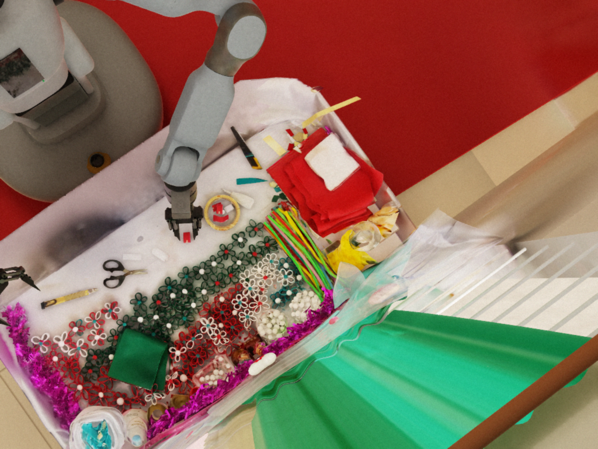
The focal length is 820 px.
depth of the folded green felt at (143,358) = 2.04 m
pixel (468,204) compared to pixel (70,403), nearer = pixel (70,403)
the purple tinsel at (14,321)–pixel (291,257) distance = 0.71 m
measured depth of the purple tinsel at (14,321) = 2.05 m
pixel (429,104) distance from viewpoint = 2.80 m
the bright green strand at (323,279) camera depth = 2.08 m
